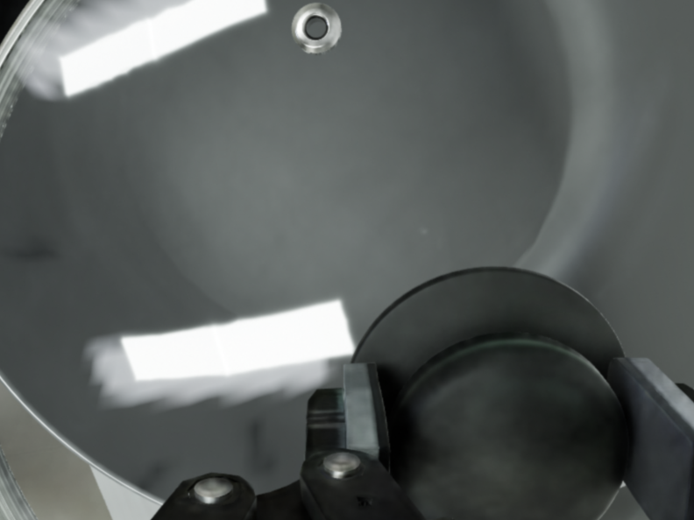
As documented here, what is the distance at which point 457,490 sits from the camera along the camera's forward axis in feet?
0.483

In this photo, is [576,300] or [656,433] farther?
[576,300]

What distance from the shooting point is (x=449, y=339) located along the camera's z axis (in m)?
0.162

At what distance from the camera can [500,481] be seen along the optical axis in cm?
14.6

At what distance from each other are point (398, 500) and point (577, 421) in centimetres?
4.7

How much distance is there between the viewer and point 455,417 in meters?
0.144

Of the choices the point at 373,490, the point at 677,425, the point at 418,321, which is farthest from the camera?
the point at 418,321

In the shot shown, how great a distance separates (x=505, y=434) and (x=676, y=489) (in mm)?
28

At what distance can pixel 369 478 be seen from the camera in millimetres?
116

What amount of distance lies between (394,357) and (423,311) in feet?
0.036

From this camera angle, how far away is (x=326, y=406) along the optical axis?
14.9 cm

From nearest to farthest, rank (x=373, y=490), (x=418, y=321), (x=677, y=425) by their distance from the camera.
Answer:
(x=373, y=490)
(x=677, y=425)
(x=418, y=321)

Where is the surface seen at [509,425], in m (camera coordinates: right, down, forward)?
(0.028, 0.029, 0.144)

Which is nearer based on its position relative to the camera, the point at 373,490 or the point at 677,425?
the point at 373,490

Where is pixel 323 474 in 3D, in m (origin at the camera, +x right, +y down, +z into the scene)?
(-0.003, 0.031, 0.117)

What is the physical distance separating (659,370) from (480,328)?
0.033 metres

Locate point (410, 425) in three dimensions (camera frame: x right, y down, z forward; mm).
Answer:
(11, 30, 147)

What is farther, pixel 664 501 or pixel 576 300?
pixel 576 300

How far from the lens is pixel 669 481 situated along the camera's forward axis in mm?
138

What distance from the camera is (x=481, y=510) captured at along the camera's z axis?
14.8 centimetres

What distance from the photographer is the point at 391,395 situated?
0.165m
